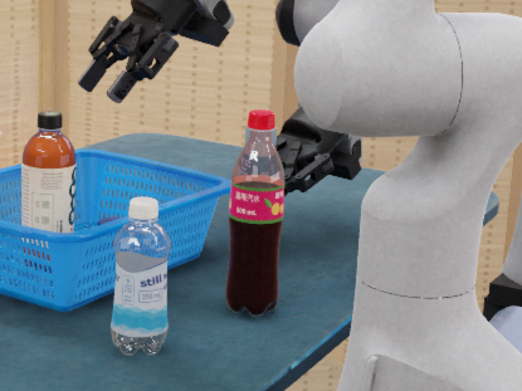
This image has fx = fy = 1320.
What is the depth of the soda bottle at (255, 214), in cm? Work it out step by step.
True size ≈ 21.8 cm
Opposite edges: (251, 315), (260, 129)
Size in pixels = √((260 - 251)² + (315 - 129)²) = 186 px
Distance from the camera = focal length × true size / size in pixels = 1320 × 21.8 / 186 = 154.7 cm
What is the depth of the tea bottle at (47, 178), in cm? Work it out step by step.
True size ≈ 6.6 cm
Opposite edges: (21, 178), (75, 180)
Size in pixels = √((75 - 21)² + (180 - 178)²) = 54 px
Distance from the camera = focal length × true size / size in pixels = 1320 × 6.6 / 54 = 161.3 cm
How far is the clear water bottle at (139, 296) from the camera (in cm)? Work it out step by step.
True size ≈ 13.9 cm
Opposite edges: (138, 349), (142, 220)
Size in pixels = √((142 - 138)² + (349 - 220)²) = 129 px
Distance from the camera = focal length × true size / size in pixels = 1320 × 13.9 / 129 = 142.2 cm
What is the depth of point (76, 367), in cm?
137.7
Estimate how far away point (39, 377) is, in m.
1.347
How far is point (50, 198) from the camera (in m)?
1.628
